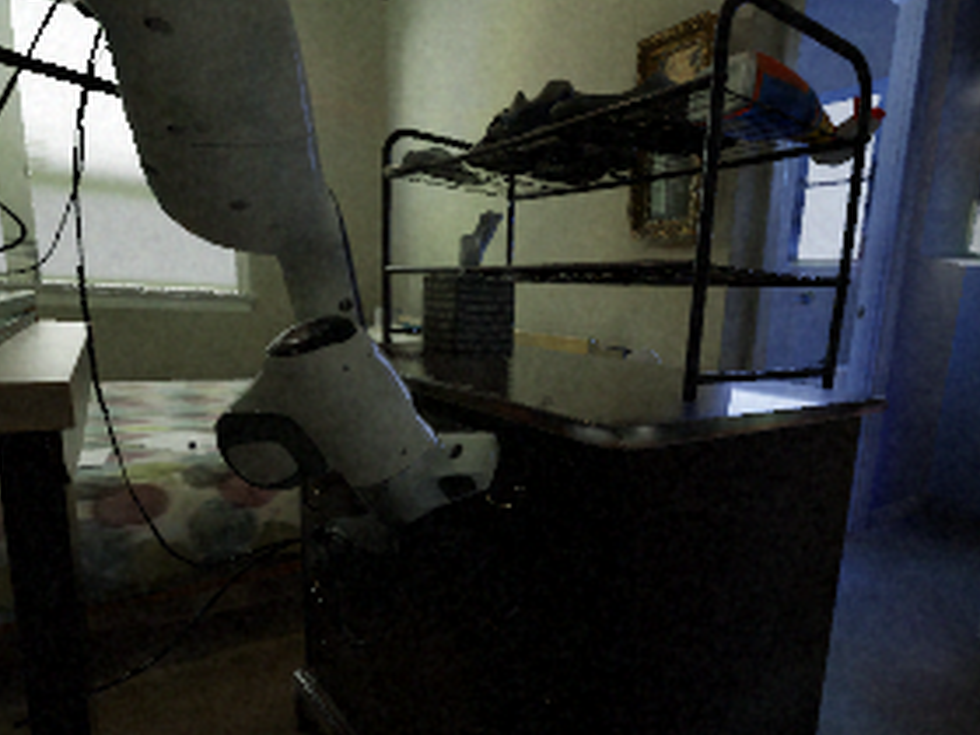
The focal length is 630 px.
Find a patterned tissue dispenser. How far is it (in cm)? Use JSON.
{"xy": [481, 316], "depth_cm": 99.8}
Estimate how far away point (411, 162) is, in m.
1.083
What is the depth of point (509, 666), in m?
0.690
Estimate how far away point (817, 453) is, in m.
0.771
